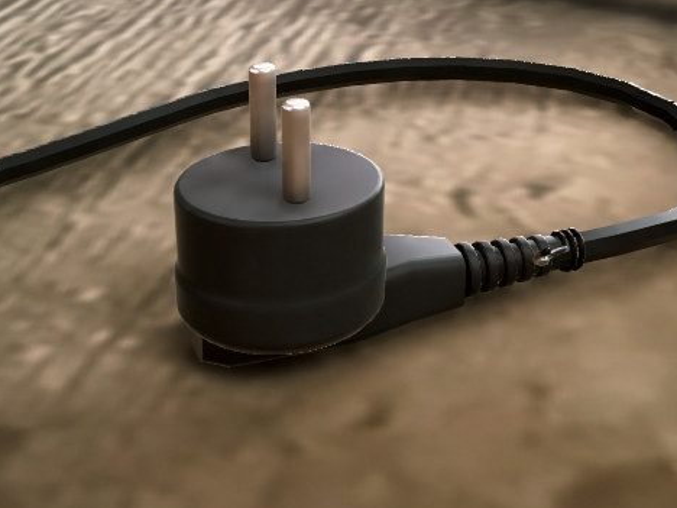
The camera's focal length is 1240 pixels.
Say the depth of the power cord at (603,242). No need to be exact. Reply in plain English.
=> I'd say 0.23 m.
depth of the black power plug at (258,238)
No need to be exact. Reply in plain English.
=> Around 0.19 m.
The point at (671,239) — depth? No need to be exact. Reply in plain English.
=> Somewhere near 0.24 m.
